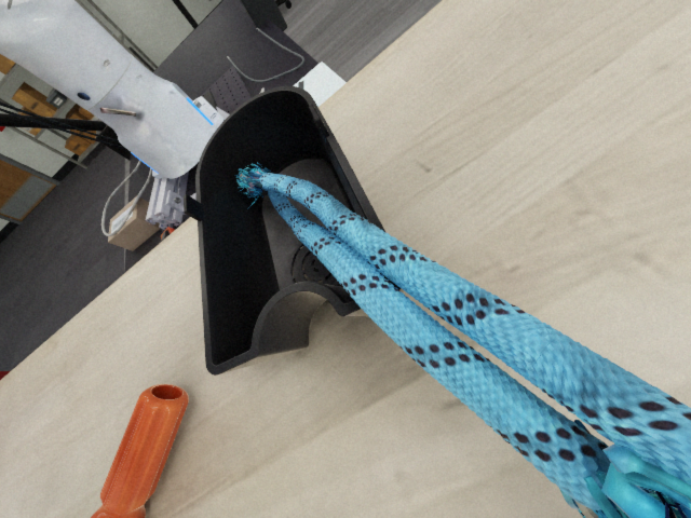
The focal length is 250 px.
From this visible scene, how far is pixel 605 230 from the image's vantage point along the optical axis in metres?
0.127

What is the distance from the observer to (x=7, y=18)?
25.0 centimetres

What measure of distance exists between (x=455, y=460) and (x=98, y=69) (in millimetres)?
548

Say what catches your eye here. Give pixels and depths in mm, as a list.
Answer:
- orange screwdriver (127, 488): 135 mm
- blue rope (659, 453): 44 mm

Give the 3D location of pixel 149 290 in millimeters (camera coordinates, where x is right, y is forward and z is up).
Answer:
(-202, 236, -32)

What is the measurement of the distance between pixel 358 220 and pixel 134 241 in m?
0.634

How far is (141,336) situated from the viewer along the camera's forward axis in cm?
21.6

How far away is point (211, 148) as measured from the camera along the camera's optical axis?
6.88 inches

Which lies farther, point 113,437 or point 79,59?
point 79,59

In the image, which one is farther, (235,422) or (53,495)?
(53,495)

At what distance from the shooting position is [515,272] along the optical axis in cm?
13.2

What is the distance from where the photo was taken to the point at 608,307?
0.116 m

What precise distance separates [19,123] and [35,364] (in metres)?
0.669

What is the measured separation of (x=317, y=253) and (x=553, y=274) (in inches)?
4.37

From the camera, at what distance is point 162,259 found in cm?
24.7

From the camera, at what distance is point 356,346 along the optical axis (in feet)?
0.478

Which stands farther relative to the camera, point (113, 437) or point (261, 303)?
point (113, 437)

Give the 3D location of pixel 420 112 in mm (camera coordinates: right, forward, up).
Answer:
(52, 190, 107)
